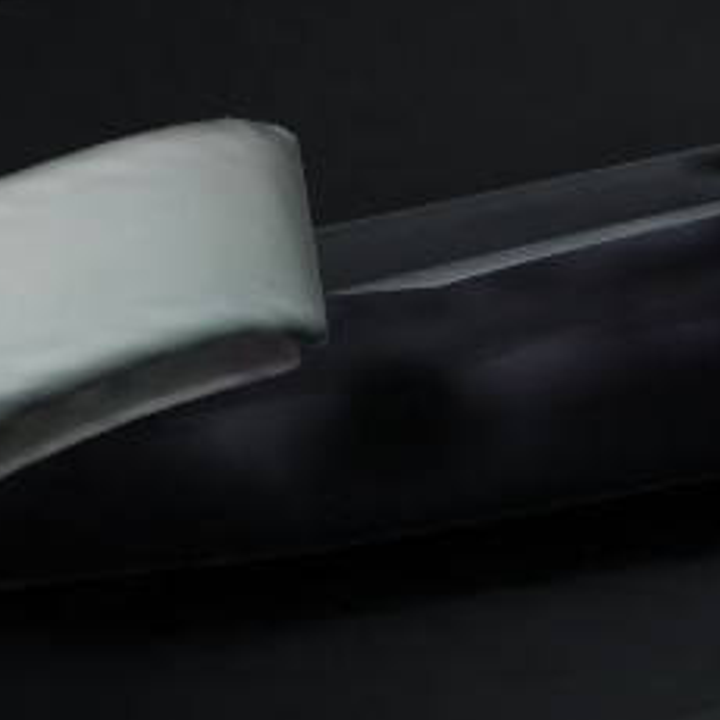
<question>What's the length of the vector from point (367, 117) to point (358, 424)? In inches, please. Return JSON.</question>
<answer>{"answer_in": 3.6}</answer>
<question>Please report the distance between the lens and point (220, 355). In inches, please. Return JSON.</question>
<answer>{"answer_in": 25.8}</answer>
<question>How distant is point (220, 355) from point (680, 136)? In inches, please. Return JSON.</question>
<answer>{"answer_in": 6.5}</answer>
